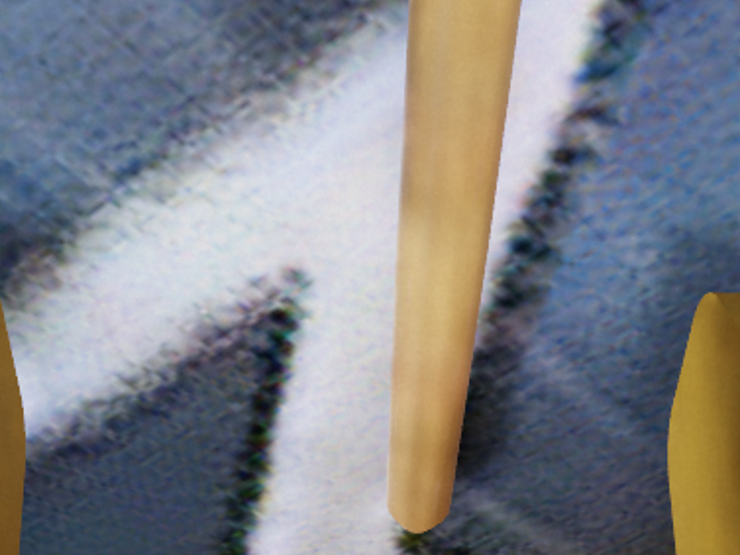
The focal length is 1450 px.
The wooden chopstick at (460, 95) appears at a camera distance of 81 millimeters.
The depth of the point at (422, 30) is 80 millimeters.
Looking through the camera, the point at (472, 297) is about 94 millimeters away.
